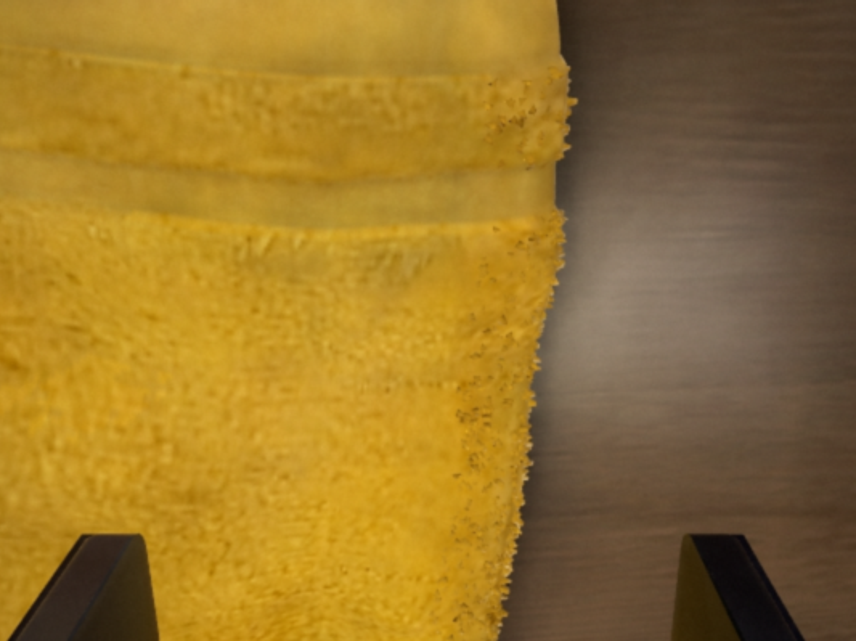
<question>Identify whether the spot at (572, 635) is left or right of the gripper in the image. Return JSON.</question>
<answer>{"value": "right"}</answer>
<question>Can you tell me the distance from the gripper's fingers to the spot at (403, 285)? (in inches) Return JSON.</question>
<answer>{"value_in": 2.1}</answer>
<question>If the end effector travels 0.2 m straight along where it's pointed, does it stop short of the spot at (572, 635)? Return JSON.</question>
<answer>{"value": false}</answer>
